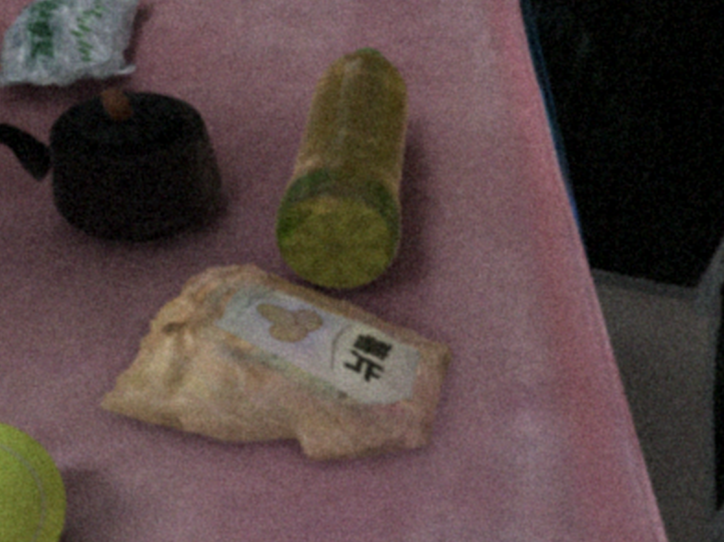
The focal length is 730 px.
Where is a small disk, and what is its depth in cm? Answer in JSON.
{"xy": [105, 124], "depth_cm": 39.6}
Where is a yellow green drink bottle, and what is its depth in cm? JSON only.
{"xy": [345, 194], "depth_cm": 35.8}
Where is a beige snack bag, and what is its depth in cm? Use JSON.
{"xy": [279, 338], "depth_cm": 33.4}
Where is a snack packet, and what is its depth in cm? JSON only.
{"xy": [32, 52], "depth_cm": 52.7}
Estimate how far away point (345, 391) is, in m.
0.33
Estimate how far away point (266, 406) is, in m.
0.32
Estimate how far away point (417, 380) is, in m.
0.34
